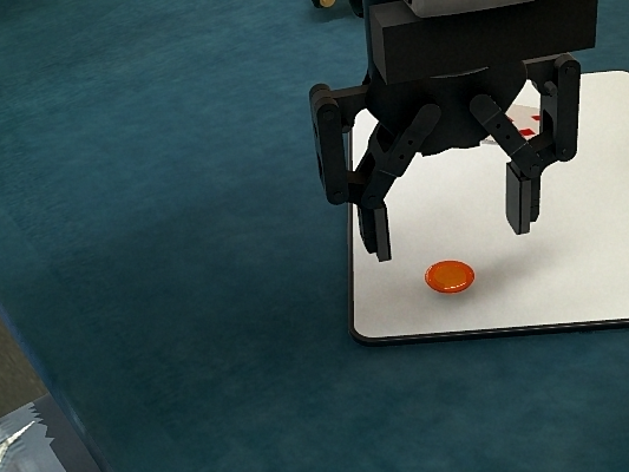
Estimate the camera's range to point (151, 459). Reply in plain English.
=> About 46.3 centimeters from the camera.
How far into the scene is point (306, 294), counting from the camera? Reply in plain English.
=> Its depth is about 55.7 centimeters.
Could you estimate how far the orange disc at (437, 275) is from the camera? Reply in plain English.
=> 53.3 centimeters from the camera.
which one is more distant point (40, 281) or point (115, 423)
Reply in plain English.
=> Point (40, 281) is further.
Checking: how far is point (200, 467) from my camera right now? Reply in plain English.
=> Roughly 45.5 centimeters.
